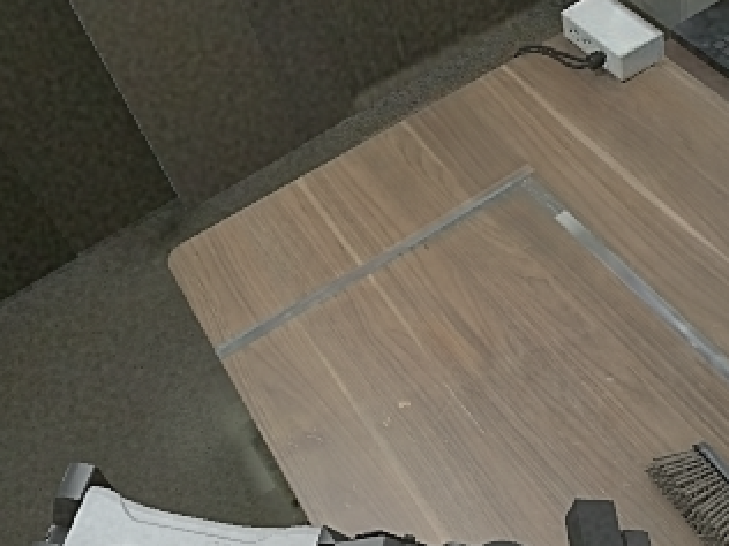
Where along the depth axis is the spot at pixel x=356, y=441, counting from the camera? Tell me briefly.
About 120 centimeters from the camera.
Are the camera and the spot at pixel x=550, y=217 less than 200 centimeters apart?
yes
what depth is the spot at pixel x=547, y=282 at
Tell me briefly.
Around 128 centimeters.
